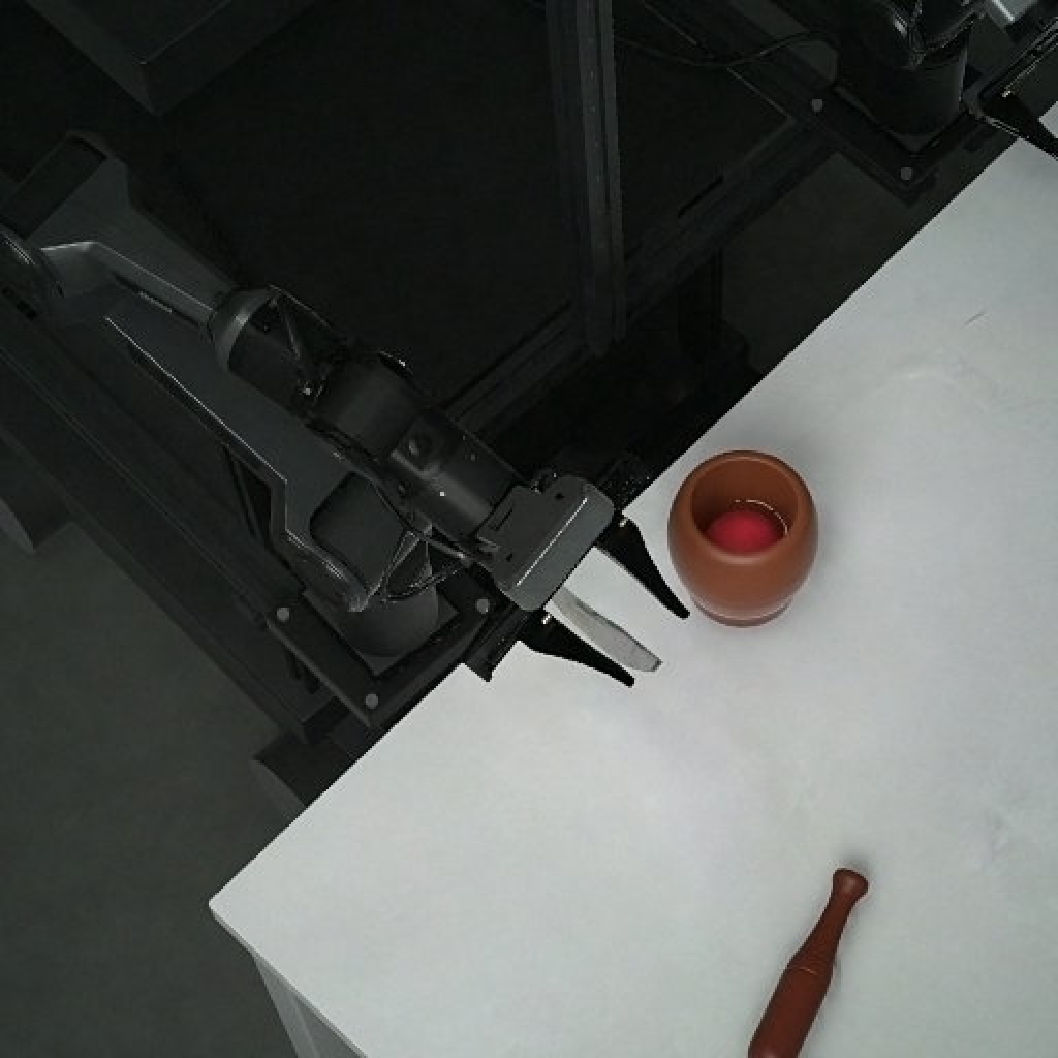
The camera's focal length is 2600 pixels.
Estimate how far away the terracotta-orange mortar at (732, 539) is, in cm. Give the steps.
Physical span ≈ 10.3 cm
Opposite edges: (667, 539), (820, 539)
Span in the image = 820 - 667 = 153 px
Distance = focal length · physical span / span in the image = 2600 · 10.3 / 153 = 175.0 cm
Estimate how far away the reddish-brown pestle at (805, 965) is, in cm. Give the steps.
Physical span ≈ 3.0 cm
Opposite edges: (789, 958), (832, 978)
Span in the image = √((832 - 789)² + (978 - 958)²) = 47 px
Distance = focal length · physical span / span in the image = 2600 · 3.0 / 47 = 166.0 cm
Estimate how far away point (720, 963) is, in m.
1.701
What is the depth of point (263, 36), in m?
2.126
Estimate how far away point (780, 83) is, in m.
2.048
